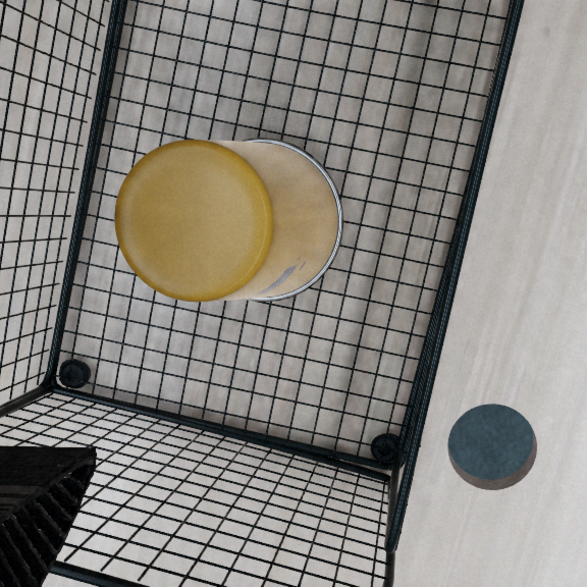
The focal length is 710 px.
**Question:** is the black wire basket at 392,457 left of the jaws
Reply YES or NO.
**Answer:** NO

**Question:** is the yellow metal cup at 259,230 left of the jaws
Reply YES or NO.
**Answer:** NO

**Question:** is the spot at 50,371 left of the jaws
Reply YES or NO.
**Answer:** YES

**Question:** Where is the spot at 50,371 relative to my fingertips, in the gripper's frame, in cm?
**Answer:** left 12.1 cm / down 8.2 cm / forward 18.9 cm

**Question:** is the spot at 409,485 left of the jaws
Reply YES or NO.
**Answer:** NO

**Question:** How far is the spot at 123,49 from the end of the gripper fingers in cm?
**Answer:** 22.3 cm

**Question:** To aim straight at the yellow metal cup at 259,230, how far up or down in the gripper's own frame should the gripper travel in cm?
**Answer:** down 0.3 cm

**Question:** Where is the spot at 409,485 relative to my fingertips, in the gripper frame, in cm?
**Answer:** right 8.1 cm / down 10.8 cm / forward 9.9 cm

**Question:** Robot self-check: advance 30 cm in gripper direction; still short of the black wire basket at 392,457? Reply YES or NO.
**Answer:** NO

